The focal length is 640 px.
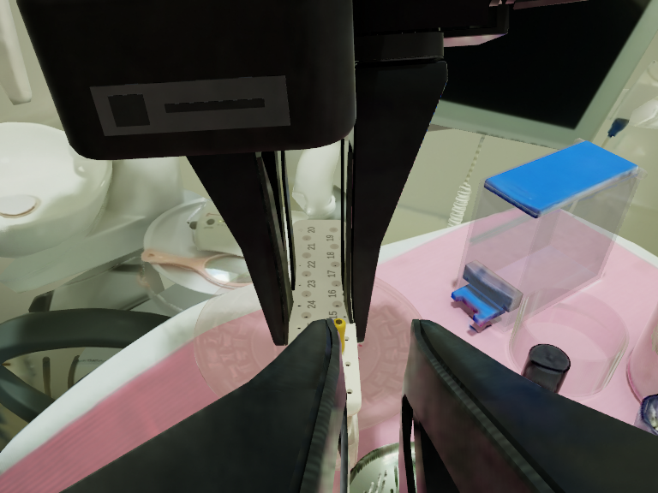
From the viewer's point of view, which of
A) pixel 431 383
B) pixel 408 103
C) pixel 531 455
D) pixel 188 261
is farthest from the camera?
pixel 188 261

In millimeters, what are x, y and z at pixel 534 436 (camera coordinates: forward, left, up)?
(50, -16, -15)

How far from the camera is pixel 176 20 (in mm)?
77

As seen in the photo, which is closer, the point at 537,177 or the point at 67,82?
the point at 67,82

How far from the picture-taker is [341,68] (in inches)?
3.26

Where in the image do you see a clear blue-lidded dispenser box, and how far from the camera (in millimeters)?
(571, 234), 360 millimeters

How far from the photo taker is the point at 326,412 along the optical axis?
5.5 centimetres

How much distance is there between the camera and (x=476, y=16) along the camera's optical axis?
9.0 centimetres

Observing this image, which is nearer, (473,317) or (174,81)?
(174,81)

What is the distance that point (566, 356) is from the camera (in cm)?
29.1

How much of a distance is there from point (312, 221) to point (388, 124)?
3.05 inches

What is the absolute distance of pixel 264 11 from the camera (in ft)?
0.250

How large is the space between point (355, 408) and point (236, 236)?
0.052 meters

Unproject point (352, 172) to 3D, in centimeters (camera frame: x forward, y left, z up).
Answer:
(15.6, -0.6, 1.8)

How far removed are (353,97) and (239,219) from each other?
0.255ft

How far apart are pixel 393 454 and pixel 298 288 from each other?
0.145 metres

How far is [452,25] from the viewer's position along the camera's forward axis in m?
0.090

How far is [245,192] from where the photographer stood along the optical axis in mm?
156
